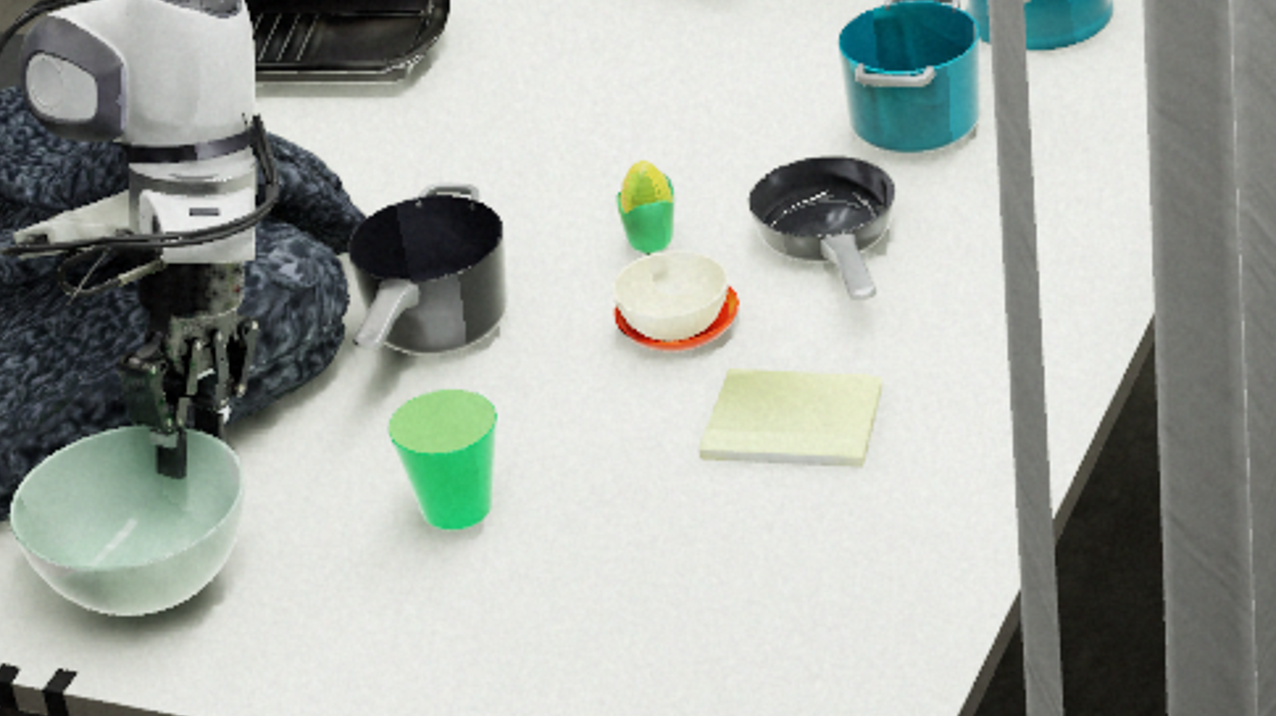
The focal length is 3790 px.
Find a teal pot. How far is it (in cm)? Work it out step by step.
Position in the image: (916, 98)
Endpoints: (841, 71), (981, 71)
Span in the image = 981 - 841 = 140 px
Real span ≈ 11.0 cm
Distance from the camera = focal length × real span / span in the image = 3790 × 11.0 / 140 = 297.8 cm
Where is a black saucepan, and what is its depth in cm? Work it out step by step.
Position in the image: (438, 290)
Endpoints: (353, 273), (504, 264)
Span in the image = √((504 - 353)² + (273 - 264)²) = 151 px
Real span ≈ 11.5 cm
Distance from the camera = focal length × real span / span in the image = 3790 × 11.5 / 151 = 288.6 cm
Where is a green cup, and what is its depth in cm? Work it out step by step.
Position in the image: (456, 469)
Endpoints: (441, 389), (441, 529)
Span in the image = 529 - 389 = 140 px
Real span ≈ 10.0 cm
Distance from the camera = focal length × real span / span in the image = 3790 × 10.0 / 140 = 270.7 cm
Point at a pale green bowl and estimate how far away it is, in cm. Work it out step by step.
Position in the image: (103, 546)
Endpoints: (10, 521), (241, 521)
Span in the image = 241 - 10 = 231 px
Real span ≈ 16.6 cm
Distance from the camera = focal length × real span / span in the image = 3790 × 16.6 / 231 = 272.4 cm
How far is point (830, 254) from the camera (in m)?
2.877
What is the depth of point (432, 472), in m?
2.661
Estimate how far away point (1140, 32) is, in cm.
313.0
